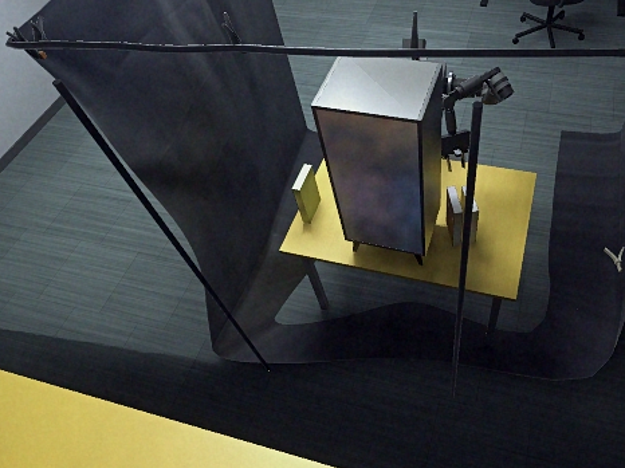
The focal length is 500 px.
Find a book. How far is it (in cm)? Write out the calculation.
Pixel: (452, 205)
Edge pixels: (453, 186), (453, 245)
Apparent size = 245 − 186 = 59 px
Real size ≈ 29.9 cm
Depth = focal length × real size / apparent size = 500 × 29.9 / 59 = 253.4 cm
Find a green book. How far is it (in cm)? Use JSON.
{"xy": [305, 196], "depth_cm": 253.1}
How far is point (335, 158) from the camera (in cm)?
196.2
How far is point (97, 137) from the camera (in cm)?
148.1
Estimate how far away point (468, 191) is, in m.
1.377
